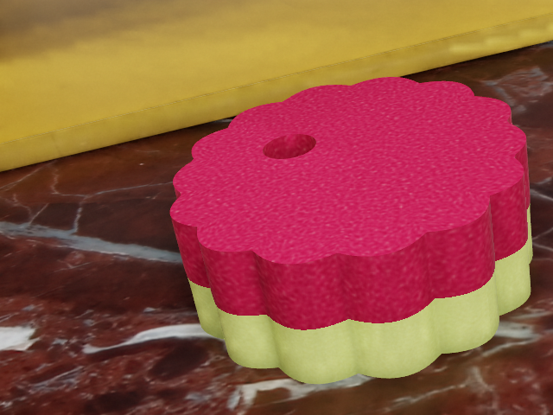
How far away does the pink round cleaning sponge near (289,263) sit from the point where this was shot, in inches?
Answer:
10.4
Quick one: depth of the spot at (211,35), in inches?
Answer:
18.9
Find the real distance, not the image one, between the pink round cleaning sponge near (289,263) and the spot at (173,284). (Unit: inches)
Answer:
3.2
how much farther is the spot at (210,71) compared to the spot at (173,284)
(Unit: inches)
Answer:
4.3
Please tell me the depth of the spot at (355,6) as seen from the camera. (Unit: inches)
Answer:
18.9
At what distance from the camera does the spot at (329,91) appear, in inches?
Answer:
13.7
